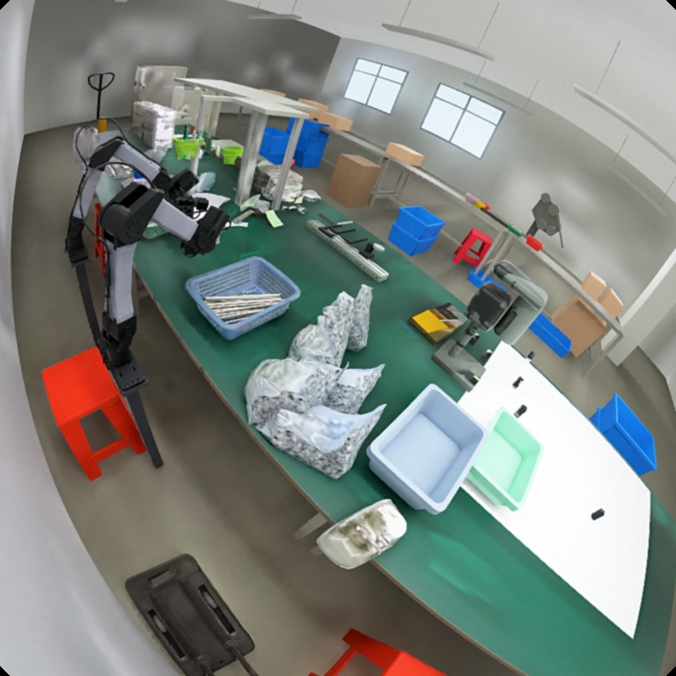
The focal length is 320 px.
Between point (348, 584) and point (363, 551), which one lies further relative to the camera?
point (348, 584)

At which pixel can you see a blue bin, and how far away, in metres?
[419,467], 0.799 metres

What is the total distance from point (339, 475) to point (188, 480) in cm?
89.6

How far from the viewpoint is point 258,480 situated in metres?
1.349

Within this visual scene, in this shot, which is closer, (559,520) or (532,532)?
(532,532)

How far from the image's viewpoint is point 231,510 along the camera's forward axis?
120.6cm

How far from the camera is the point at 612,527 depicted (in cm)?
80.1

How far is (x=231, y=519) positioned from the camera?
1.179 metres

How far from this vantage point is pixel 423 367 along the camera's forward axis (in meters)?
1.089

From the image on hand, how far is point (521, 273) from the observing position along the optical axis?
0.903 metres

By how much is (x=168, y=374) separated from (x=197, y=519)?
2.545 feet

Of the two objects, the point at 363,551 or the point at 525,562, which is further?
the point at 525,562

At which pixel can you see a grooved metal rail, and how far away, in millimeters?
[333,237], 1473 millimeters

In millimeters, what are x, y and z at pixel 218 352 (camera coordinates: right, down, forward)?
(-331, 40, 859)

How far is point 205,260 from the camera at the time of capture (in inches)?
43.96

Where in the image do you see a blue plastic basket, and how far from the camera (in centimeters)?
[229, 334], 86.5 centimeters

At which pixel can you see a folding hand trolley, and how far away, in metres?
[189,604], 0.809 metres

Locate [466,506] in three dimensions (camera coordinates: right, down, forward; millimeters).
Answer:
(348, 458, 754)

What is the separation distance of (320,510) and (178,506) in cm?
86.2

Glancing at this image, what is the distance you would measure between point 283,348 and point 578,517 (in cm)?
119.6

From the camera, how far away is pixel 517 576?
623 millimetres
